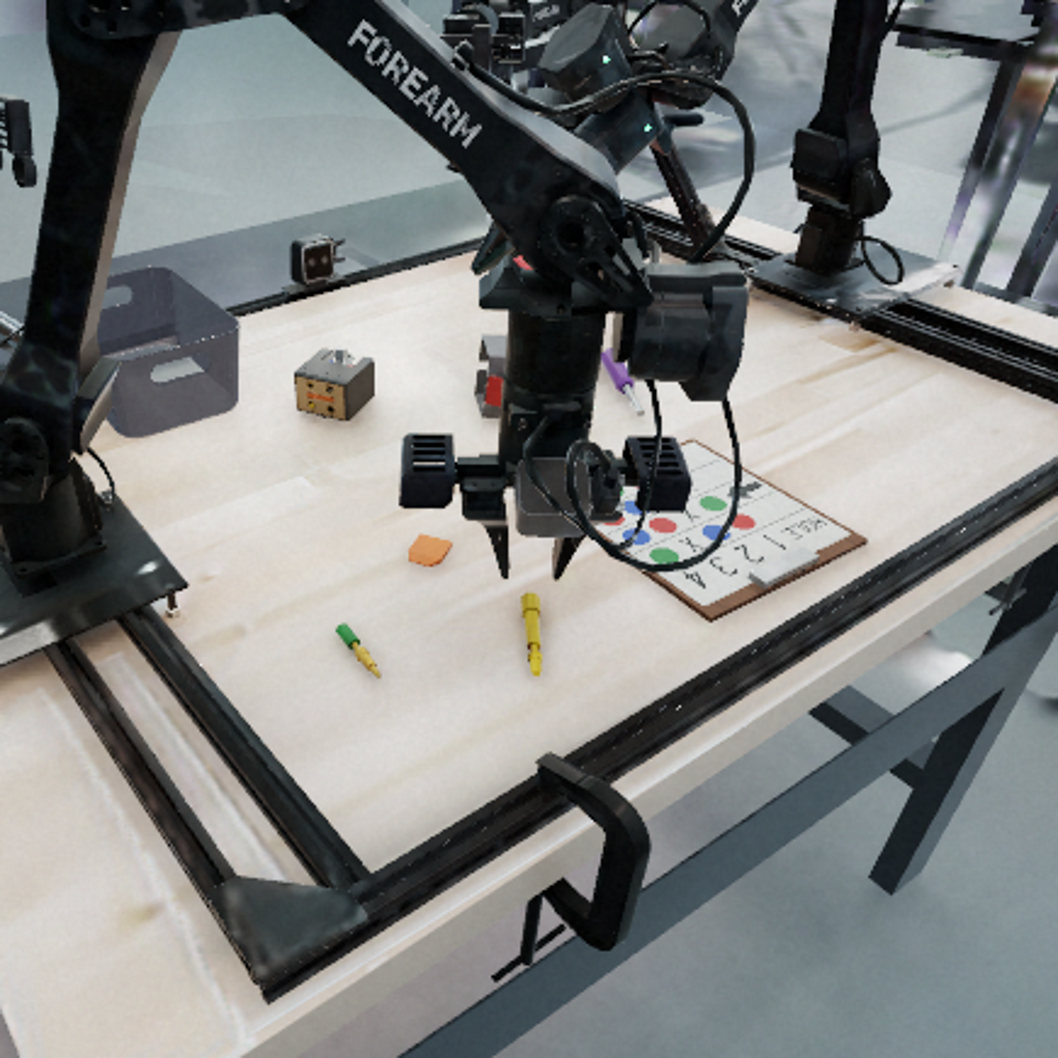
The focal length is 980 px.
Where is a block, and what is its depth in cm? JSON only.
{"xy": [356, 395], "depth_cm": 91.2}
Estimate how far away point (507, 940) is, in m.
1.411
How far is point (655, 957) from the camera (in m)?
1.388
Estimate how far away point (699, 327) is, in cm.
54.1
